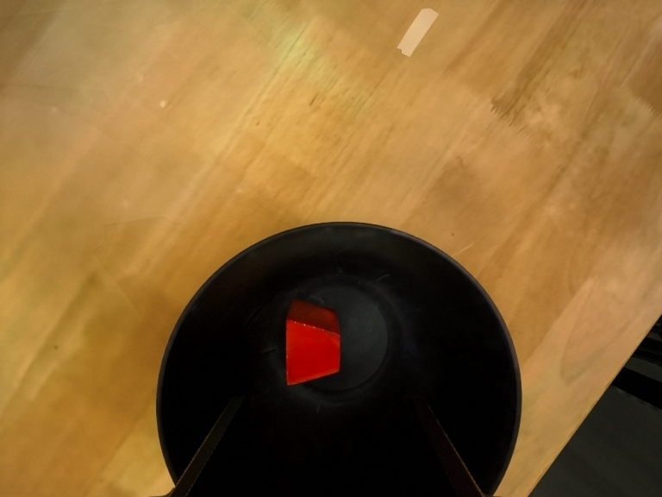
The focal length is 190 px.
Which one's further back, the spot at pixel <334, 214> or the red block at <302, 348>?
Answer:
spot at pixel <334, 214>
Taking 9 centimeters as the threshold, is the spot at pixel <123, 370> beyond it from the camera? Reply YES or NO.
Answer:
YES
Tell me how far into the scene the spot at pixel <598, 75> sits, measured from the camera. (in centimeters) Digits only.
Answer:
15.9
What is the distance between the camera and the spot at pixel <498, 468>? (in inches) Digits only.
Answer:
3.7
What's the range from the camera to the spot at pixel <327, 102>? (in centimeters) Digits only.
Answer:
15.5
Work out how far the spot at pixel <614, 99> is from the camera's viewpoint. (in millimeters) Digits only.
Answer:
160
